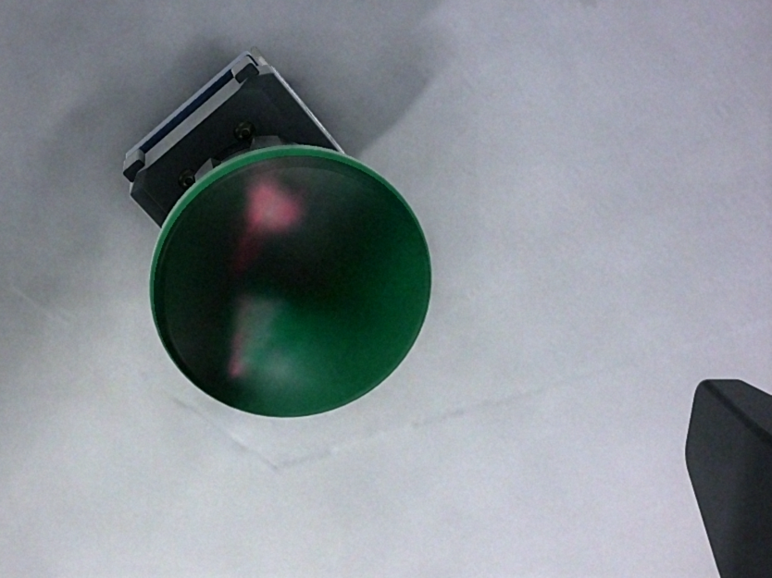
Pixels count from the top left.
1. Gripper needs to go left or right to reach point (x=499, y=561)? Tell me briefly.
Right for point (x=499, y=561).
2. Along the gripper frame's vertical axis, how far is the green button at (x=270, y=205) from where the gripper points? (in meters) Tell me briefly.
Move 0.012 metres up.
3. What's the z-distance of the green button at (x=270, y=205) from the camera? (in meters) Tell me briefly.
The green button at (x=270, y=205) sits about 0.144 metres away.
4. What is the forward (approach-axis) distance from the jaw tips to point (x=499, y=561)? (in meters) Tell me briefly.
0.113 metres more.
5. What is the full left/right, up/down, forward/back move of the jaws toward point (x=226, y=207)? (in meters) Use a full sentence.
It's 0.008 metres to the left, 0.012 metres up and 0.034 metres forward.
